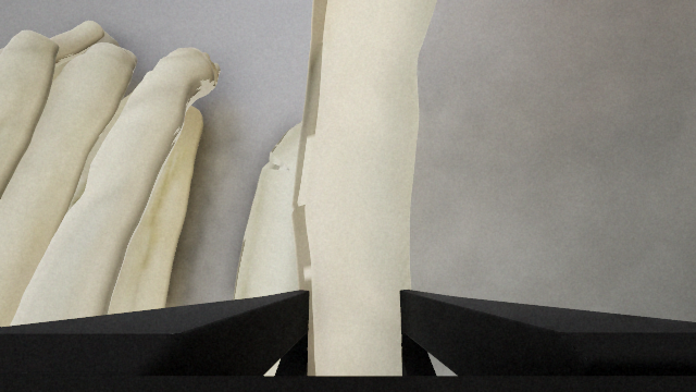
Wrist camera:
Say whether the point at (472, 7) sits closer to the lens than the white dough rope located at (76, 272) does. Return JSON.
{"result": false}
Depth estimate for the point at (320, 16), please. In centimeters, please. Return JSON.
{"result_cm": 10.7}
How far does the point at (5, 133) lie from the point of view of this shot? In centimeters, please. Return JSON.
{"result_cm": 16.1}
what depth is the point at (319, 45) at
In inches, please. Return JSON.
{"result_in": 4.2}
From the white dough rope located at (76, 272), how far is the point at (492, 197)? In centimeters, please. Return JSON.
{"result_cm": 19.5}
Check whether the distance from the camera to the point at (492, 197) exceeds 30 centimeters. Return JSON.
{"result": false}
